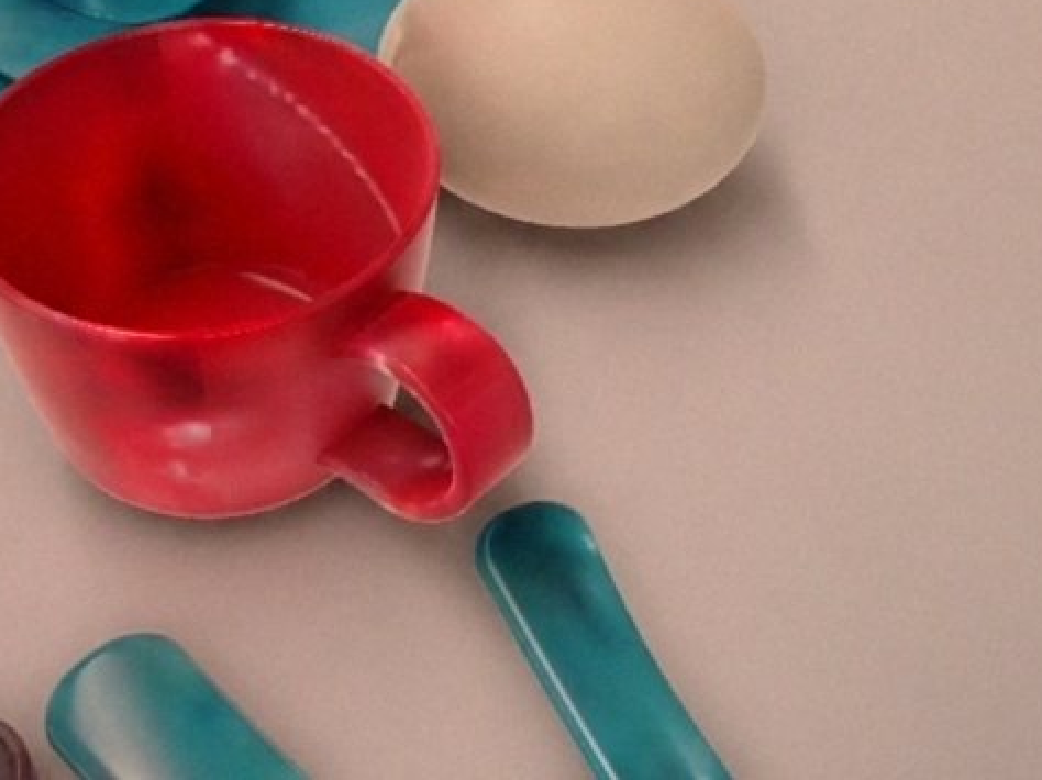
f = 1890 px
Is the red mug's width under 24 mm? no
How far away does the egg sit from the point where this was shot? about 249 mm
Determine whether the teal utensil at (557,627) or the red mug is closer to the camera. the teal utensil
